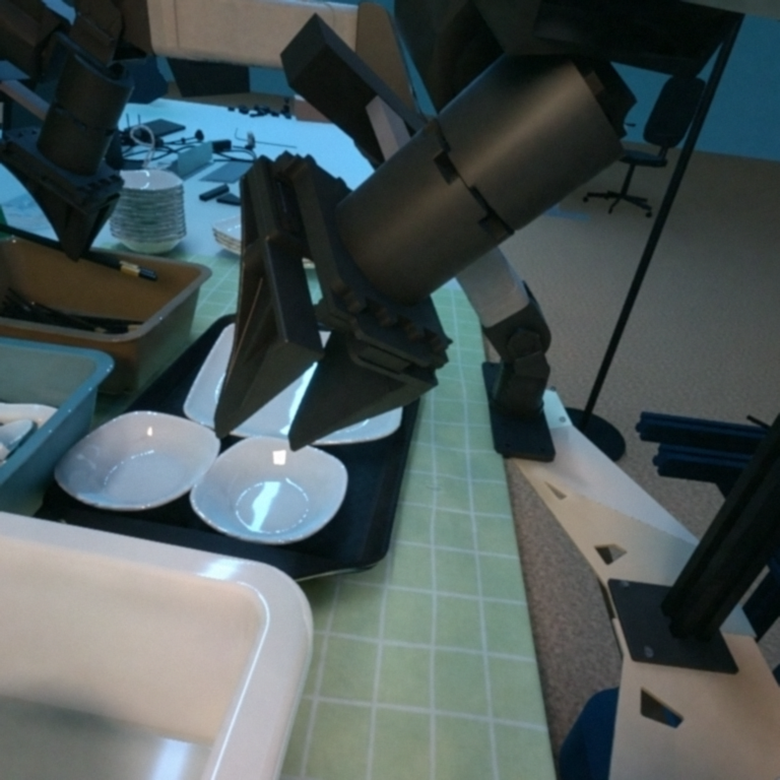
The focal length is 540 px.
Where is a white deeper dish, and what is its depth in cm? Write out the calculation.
Location: (270, 509)
Edges: (201, 474), (339, 508)
Size in the image = √((339 - 201)² + (508 - 474)²) = 142 px
Actual size ≈ 12.8 cm
Distance from the camera = focal length · actual size / size in the image = 540 · 12.8 / 142 = 48.7 cm
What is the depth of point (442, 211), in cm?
20.6
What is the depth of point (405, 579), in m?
0.456
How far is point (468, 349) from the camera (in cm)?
81.3
